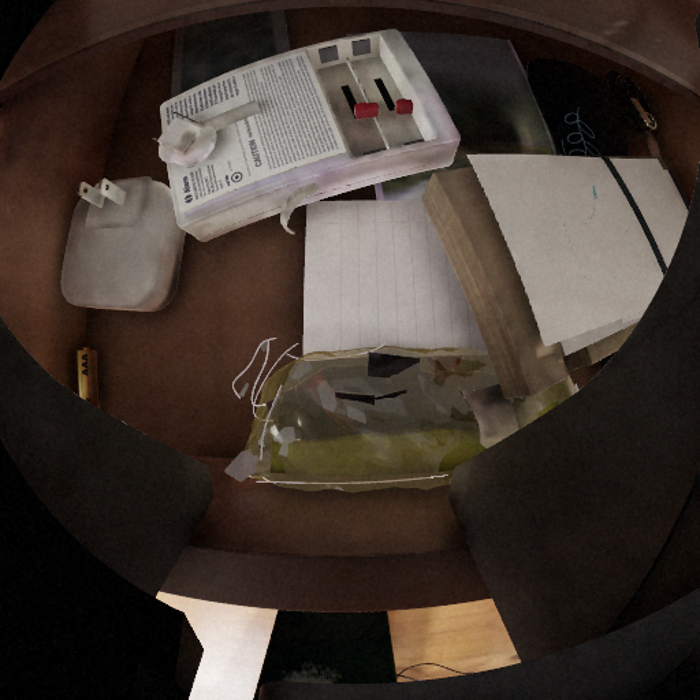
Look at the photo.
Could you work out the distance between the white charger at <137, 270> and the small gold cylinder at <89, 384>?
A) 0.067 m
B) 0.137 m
A

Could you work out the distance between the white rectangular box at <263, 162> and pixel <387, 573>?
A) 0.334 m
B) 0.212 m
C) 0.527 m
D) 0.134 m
D

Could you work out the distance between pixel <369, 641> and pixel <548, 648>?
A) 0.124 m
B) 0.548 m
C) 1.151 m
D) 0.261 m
D

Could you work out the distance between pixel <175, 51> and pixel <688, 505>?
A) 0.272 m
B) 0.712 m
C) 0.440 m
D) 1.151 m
A

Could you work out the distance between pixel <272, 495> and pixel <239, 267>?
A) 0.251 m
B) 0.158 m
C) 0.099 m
C

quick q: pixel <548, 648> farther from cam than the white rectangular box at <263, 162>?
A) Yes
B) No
B

